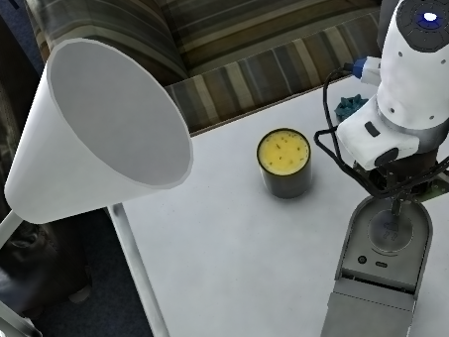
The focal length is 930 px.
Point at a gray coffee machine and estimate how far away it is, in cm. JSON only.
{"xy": [393, 247], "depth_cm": 123.8}
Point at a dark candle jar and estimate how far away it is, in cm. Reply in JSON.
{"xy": [292, 166], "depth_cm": 152.3}
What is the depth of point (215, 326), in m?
1.530
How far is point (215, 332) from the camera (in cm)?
152.7
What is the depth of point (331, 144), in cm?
164.0
